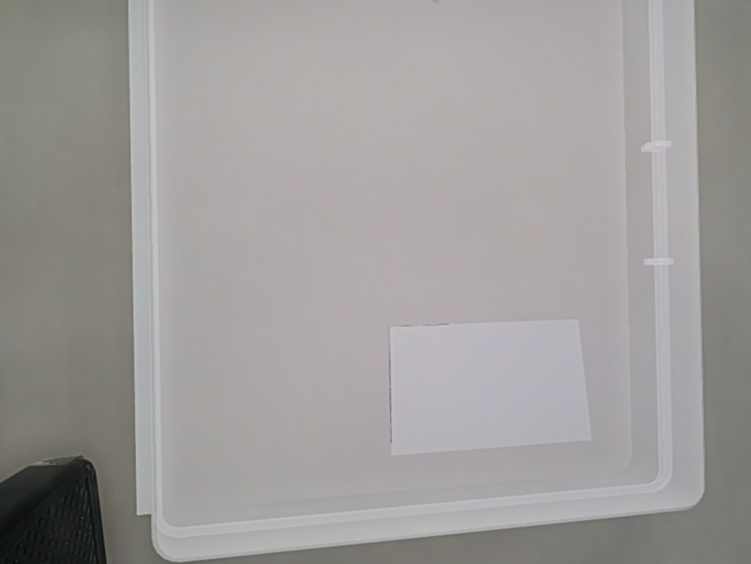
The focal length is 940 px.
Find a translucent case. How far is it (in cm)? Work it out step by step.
Location: (456, 132)
Edges: (131, 200), (698, 190)
Size in the image = sqrt((698 - 131)**2 + (200 - 190)**2) = 567 px
True size ~ 9.2 cm
Depth = focal length * true size / size in the image = 940 * 9.2 / 567 = 15.3 cm
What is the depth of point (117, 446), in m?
0.16
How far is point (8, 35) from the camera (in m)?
0.16
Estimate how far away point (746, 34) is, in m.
0.20
